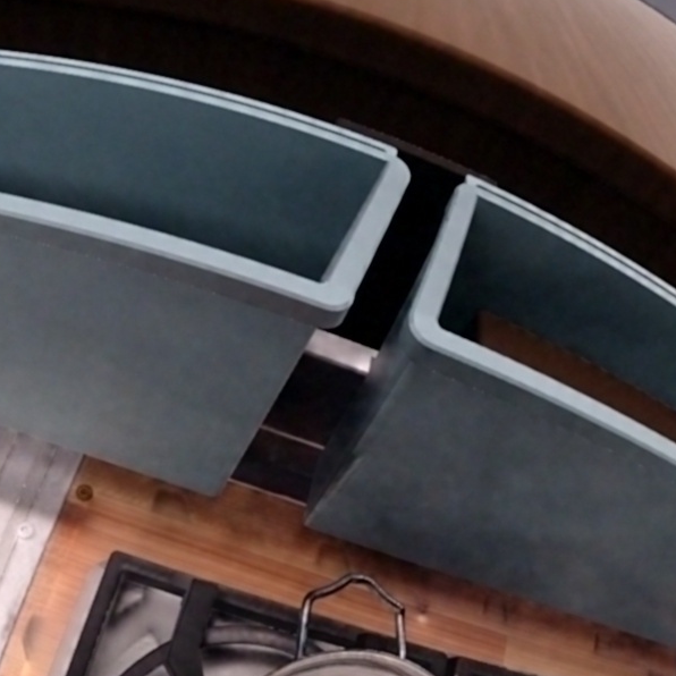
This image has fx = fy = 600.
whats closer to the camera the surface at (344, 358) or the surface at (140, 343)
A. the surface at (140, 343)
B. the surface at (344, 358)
A
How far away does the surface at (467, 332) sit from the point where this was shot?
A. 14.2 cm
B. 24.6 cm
A
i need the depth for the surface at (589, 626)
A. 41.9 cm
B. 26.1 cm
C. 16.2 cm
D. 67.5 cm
B
